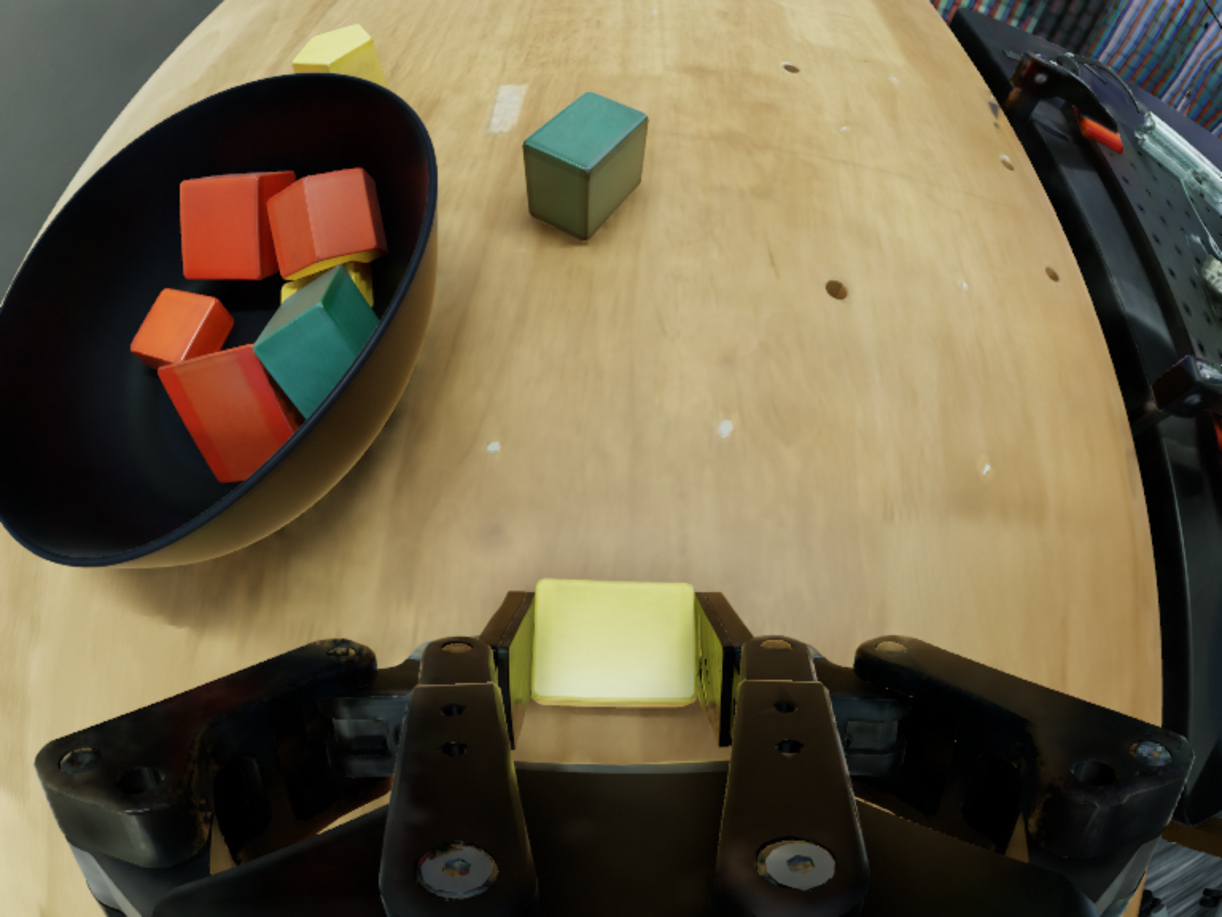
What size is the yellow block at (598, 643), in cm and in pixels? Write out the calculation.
Real span ≈ 3.6 cm
Endpoints: (533, 641), (695, 647)
Span in the image = √((695 - 533)² + (647 - 641)²) = 162 px
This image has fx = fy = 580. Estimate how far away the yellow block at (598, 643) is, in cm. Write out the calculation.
Distance from the camera = focal length × real span / span in the image = 580 × 3.6 / 162 = 12.9 cm
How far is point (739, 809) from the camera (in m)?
0.042
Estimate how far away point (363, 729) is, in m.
0.081
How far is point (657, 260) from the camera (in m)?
0.203
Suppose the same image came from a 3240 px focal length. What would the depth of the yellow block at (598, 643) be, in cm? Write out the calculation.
Distance from the camera = focal length × real span / span in the image = 3240 × 3.6 / 162 = 72.0 cm
